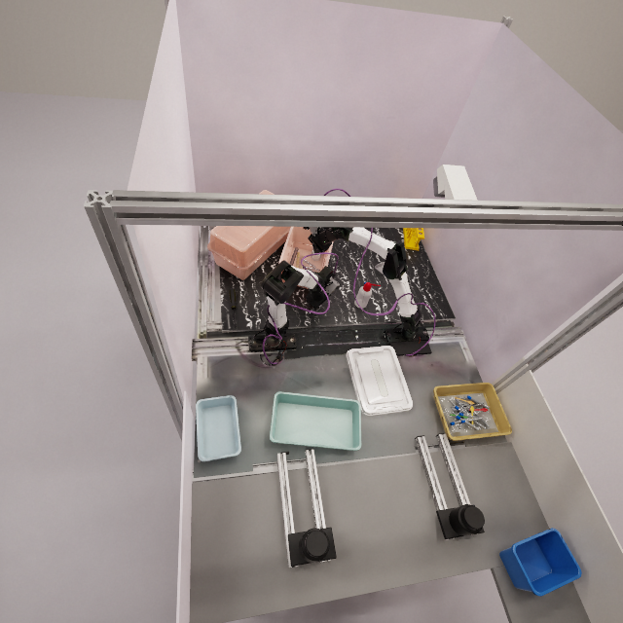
[INFO] pixel 286,247 → the light blue tub at 215,417 length (feet): 2.7
[INFO] distance camera to the white box lid at 381,381 (feet): 5.2
[INFO] nearest to cam (the light blue tub at 215,417|pixel 197,619): pixel 197,619
[INFO] the yellow tray at 507,430 depth from viewpoint (feet): 5.0
[INFO] farther one between pixel 286,247 and pixel 319,484: pixel 286,247
